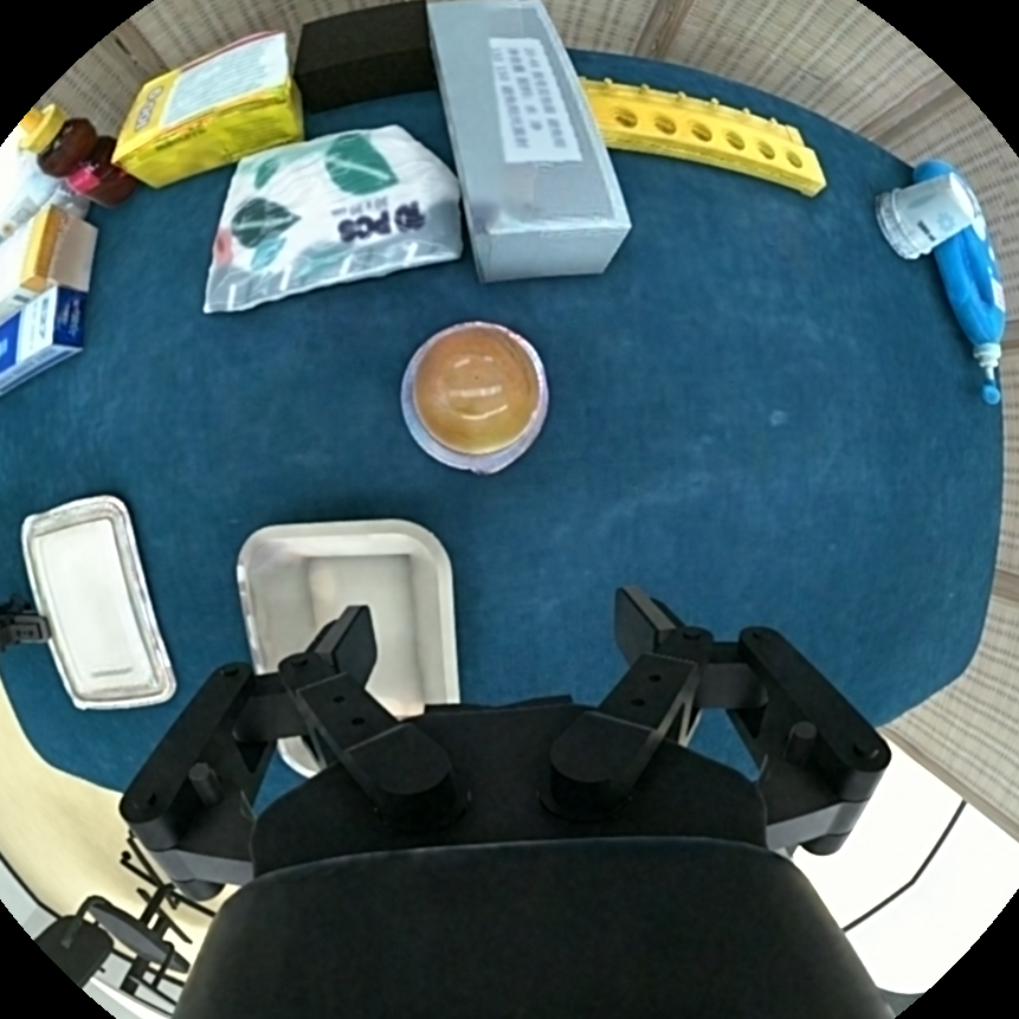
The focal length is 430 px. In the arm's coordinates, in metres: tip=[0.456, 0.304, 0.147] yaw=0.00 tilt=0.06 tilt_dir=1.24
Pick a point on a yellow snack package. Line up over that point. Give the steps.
Yellow snack package: pixel (242, 108)
Where the gripper would land: (486, 545)
Error right in the picture ≈ -0.149 m
Error up in the picture ≈ 0.311 m
Picture right, in the arm's axes = (cos(yaw), sin(yaw)) = (cos(0.00), sin(0.00)) = (1.000, 0.000)
Picture up, in the arm's axes = (-sin(yaw), cos(yaw)) = (0.000, 1.000)
Move = error right · picture right + error up · picture up = -0.149 · (1.000, 0.000) + 0.311 · (0.000, 1.000) = (-0.149, 0.311) m
Target = tip + move = (0.456, 0.304) + (-0.149, 0.311) = (0.307, 0.615) m
Distance to move = √((-0.149)² + 0.311²) = 0.345 m
Lined up already (within 0.02 m)? 0.345 ≥ 0.02, so no
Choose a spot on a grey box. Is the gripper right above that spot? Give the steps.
Grey box: pixel (513, 187)
Where the gripper would land: (486, 545)
Error right in the picture ≈ 0.023 m
Error up in the picture ≈ 0.200 m
Picture right, in the arm's axes = (cos(yaw), sin(yaw)) = (cos(0.00), sin(0.00)) = (1.000, 0.000)
Picture up, in the arm's axes = (-sin(yaw), cos(yaw)) = (0.000, 1.000)
Move = error right · picture right + error up · picture up = 0.023 · (1.000, 0.000) + 0.200 · (0.000, 1.000) = (0.023, 0.200) m
Target = tip + move = (0.456, 0.304) + (0.023, 0.200) = (0.479, 0.504) m
Distance to move = √(0.023² + 0.200²) = 0.201 m
Lined up (within 0.02 m)? 0.201 ≥ 0.02, so no
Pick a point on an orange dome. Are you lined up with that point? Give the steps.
Orange dome: pixel (501, 393)
Where the gripper would land: (486, 545)
Error right in the picture ≈ 0.011 m
Error up in the picture ≈ 0.086 m
Picture right, in the arm's axes = (cos(yaw), sin(yaw)) = (cos(0.00), sin(0.00)) = (1.000, 0.000)
Picture up, in the arm's axes = (-sin(yaw), cos(yaw)) = (0.000, 1.000)
Move = error right · picture right + error up · picture up = 0.011 · (1.000, 0.000) + 0.086 · (0.000, 1.000) = (0.011, 0.086) m
Target = tip + move = (0.456, 0.304) + (0.011, 0.086) = (0.467, 0.390) m
Distance to move = √(0.011² + 0.086²) = 0.087 m
Lined up (within 0.02 m)? 0.087 ≥ 0.02, so no
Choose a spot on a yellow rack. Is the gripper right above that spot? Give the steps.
Yellow rack: pixel (723, 128)
Where the gripper would land: (486, 545)
Error right in the picture ≈ 0.200 m
Error up in the picture ≈ 0.319 m
Picture right, in the arm's axes = (cos(yaw), sin(yaw)) = (cos(0.00), sin(0.00)) = (1.000, 0.000)
Picture up, in the arm's axes = (-sin(yaw), cos(yaw)) = (0.000, 1.000)
Move = error right · picture right + error up · picture up = 0.200 · (1.000, 0.000) + 0.319 · (0.000, 1.000) = (0.200, 0.319) m
Target = tip + move = (0.456, 0.304) + (0.200, 0.319) = (0.656, 0.623) m
Distance to move = √(0.200² + 0.319²) = 0.377 m
Lined up (within 0.02 m)? 0.377 ≥ 0.02, so no
